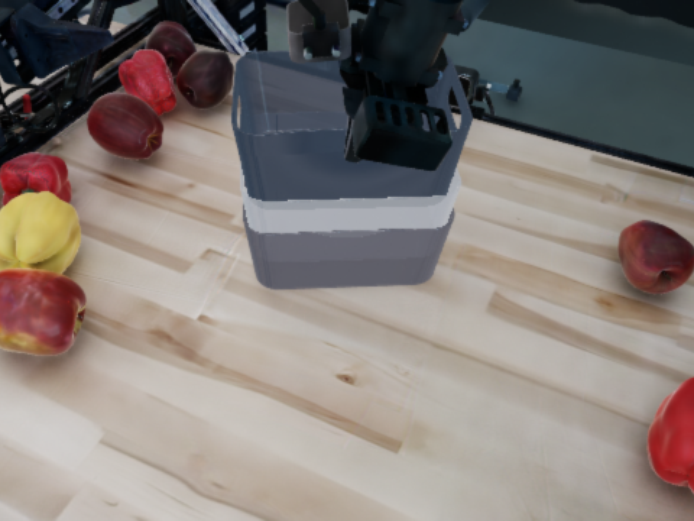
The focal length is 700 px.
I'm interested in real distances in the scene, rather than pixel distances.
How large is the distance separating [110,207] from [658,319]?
573 mm

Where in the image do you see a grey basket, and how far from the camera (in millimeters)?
[298, 268], 657 millimeters

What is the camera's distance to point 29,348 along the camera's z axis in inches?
22.53

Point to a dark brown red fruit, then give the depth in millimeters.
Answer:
(197, 73), 858 millimeters

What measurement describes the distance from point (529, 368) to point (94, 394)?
38.1cm

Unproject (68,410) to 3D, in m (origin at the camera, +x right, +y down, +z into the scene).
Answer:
(-0.234, 0.126, 0.574)

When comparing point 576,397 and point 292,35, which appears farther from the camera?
point 576,397

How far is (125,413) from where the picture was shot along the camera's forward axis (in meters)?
0.575

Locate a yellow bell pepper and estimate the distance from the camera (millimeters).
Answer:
(26, 217), 645 millimeters

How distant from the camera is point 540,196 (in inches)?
31.62

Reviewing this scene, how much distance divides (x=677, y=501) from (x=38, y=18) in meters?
0.642

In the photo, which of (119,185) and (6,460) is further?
(119,185)

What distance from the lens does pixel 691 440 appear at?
51.0cm

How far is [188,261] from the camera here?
0.705 meters

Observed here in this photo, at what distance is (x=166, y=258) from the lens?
707 millimetres

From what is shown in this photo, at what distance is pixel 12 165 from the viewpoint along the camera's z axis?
70.6cm

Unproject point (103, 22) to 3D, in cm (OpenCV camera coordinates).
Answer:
(-30.8, -30.0, 86.6)

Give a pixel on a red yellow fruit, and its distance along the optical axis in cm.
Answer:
(48, 297), 57.4 cm

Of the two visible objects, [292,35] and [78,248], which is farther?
[78,248]

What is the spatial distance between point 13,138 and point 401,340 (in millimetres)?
513

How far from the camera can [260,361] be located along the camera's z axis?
620 millimetres
